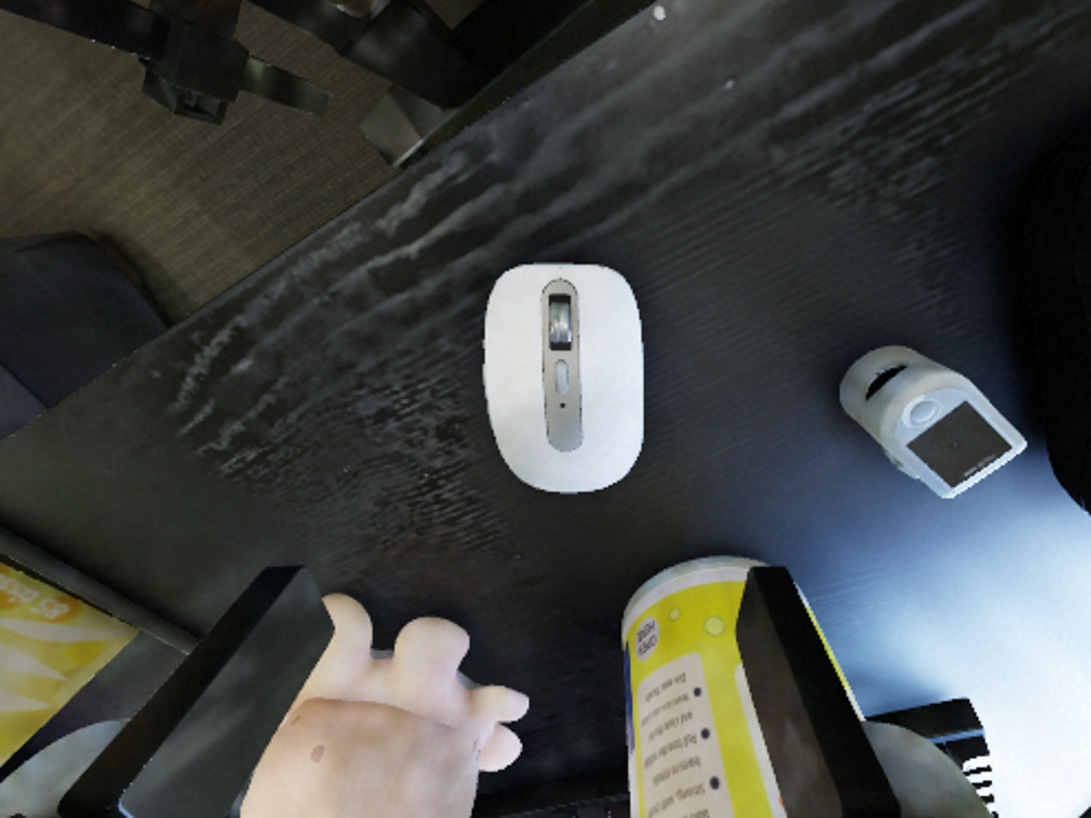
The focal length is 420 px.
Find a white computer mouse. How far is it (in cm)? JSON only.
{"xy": [571, 358], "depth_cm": 14.6}
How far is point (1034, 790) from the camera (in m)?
0.357
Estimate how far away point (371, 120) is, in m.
0.661
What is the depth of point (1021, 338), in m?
0.172
